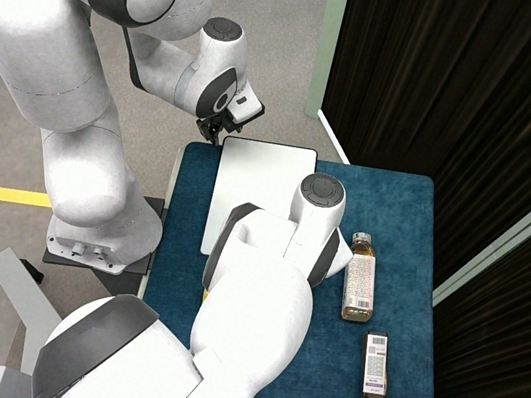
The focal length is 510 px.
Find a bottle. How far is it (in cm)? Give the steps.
Position in the image: (358, 275)
Edges: (356, 320), (361, 240)
Size in the image = sqrt((361 - 356)^2 + (320 - 240)^2) = 80 px
Physical size ≈ 16.9 cm
Depth = focal length * physical size / size in the image = 510 * 16.9 / 80 = 107.7 cm
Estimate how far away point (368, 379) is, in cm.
96.5
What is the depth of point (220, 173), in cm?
115.8
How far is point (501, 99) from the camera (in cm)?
110.4
